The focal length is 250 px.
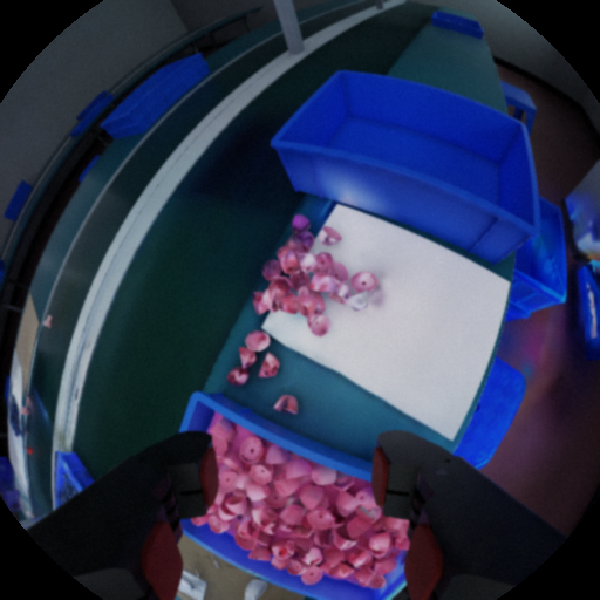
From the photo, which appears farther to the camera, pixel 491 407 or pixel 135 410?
pixel 491 407

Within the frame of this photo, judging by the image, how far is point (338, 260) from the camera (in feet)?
1.254

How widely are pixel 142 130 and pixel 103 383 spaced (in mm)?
1012

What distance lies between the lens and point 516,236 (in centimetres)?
24.0

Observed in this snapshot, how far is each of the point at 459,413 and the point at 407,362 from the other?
0.385ft

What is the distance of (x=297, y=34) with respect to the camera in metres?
0.620

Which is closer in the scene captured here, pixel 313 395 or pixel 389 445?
pixel 389 445

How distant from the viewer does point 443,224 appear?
322 mm

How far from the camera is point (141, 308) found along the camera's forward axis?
1.592 ft

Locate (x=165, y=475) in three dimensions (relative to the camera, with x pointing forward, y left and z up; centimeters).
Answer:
(7.9, 6.0, -7.8)

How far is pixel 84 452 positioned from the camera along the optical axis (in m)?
0.424

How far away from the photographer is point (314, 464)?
271 millimetres

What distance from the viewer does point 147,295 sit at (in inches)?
19.30

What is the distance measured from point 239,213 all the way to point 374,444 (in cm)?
49.1

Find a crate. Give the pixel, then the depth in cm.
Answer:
(424, 169), 39.9 cm

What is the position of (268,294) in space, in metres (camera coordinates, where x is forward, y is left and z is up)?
(0.349, 0.044, 0.007)

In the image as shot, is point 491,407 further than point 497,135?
Yes

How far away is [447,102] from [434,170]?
0.514 feet
